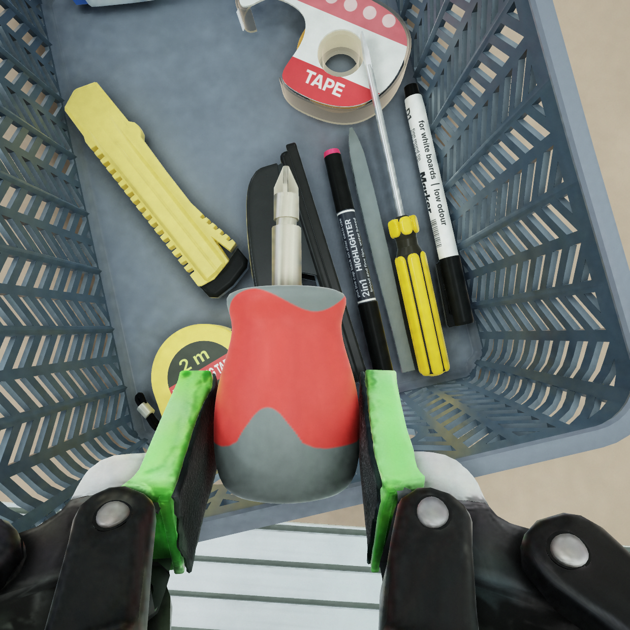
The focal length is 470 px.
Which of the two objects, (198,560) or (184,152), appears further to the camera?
(198,560)

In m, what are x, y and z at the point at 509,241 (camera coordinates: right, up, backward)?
(0.084, 0.032, -0.204)

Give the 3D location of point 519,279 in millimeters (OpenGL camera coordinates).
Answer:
(89, 15, -203)

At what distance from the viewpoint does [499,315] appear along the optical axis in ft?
0.78

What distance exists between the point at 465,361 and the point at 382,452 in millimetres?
192

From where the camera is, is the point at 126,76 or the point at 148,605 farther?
the point at 126,76

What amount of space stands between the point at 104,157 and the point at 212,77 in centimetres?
7.8

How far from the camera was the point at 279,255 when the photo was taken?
0.11m

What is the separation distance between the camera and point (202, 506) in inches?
3.96

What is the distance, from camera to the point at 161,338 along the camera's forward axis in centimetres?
26.9

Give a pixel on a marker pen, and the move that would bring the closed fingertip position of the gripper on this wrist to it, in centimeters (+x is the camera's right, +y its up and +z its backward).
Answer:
[451, 269], offset (8.0, 4.7, -13.4)

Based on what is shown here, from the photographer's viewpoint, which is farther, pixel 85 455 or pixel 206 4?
pixel 206 4

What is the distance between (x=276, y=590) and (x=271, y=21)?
0.42 metres

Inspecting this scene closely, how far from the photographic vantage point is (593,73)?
10.78 inches

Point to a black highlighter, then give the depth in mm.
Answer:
(371,318), 254 mm

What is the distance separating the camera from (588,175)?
0.14 m

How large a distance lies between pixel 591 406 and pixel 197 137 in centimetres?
23.9

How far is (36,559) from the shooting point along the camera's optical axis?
71 millimetres

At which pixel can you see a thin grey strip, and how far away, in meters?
(397, 328), 0.262 meters

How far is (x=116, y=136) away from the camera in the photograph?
0.837ft
